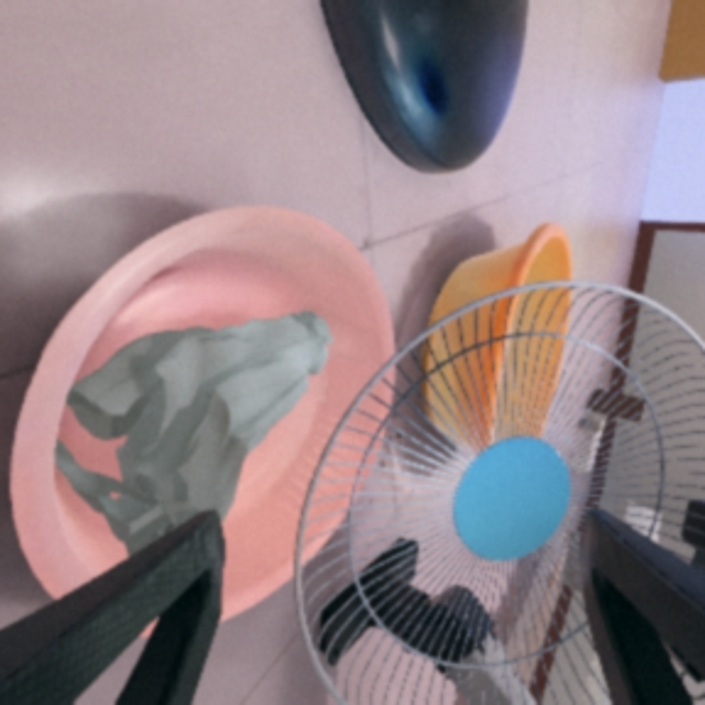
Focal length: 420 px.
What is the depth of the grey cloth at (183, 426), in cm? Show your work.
Real size ≈ 18.9 cm
Opposite edges: (83, 501), (325, 320)
Size in the image = √((325 − 83)² + (501 − 320)²) = 302 px
Distance = focal length × real size ÷ size in the image = 420 × 18.9 ÷ 302 = 26.3 cm
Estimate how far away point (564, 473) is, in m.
0.346
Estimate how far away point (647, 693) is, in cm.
7.4
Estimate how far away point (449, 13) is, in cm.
39.3
